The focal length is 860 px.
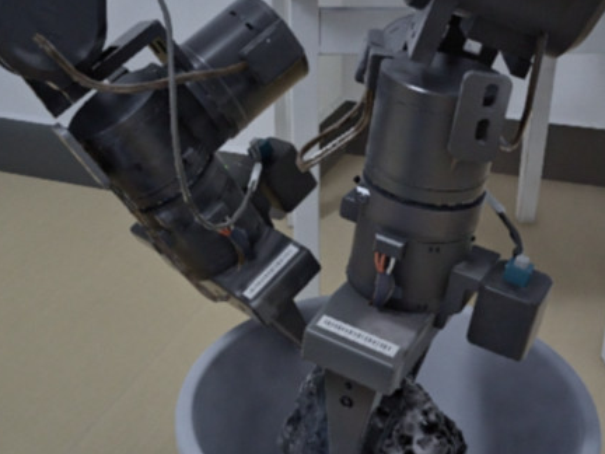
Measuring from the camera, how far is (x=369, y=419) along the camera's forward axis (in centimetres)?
42.3

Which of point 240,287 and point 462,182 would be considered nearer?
point 462,182

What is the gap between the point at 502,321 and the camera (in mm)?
389

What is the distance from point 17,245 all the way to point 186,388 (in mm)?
773

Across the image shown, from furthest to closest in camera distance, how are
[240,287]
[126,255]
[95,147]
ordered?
[126,255], [240,287], [95,147]

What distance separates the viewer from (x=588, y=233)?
1199 mm

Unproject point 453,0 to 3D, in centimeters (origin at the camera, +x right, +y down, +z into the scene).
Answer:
(5.9, -8.8, 33.3)

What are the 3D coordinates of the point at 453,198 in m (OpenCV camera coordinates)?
(0.066, -0.013, 0.373)

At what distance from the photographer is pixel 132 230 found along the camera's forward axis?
490mm

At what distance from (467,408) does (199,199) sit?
9.42 inches

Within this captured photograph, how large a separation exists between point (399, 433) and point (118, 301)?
0.668m

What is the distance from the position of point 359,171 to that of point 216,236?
94.2cm

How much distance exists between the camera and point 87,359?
36.88 inches

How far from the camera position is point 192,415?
45.8 centimetres

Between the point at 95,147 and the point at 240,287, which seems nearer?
the point at 95,147

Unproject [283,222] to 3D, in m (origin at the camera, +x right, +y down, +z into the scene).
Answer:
(-0.027, -0.007, 1.237)

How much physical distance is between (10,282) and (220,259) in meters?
0.683

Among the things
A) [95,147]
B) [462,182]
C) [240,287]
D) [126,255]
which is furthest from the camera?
[126,255]

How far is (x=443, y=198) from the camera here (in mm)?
372

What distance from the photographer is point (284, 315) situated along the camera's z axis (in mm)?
529

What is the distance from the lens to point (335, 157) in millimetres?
1429

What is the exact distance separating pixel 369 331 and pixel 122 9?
3.072 ft
